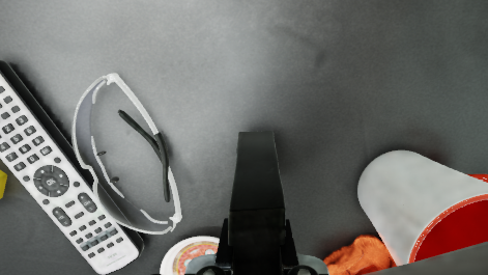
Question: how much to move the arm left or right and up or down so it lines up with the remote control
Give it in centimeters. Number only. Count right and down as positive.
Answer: (-17, -1)

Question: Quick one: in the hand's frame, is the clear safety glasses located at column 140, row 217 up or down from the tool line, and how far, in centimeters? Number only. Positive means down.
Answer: 5

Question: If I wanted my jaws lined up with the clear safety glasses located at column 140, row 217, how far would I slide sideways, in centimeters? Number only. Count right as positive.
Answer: -11

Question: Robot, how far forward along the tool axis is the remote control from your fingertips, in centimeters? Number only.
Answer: 9

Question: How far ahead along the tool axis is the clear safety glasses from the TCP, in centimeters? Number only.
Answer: 11

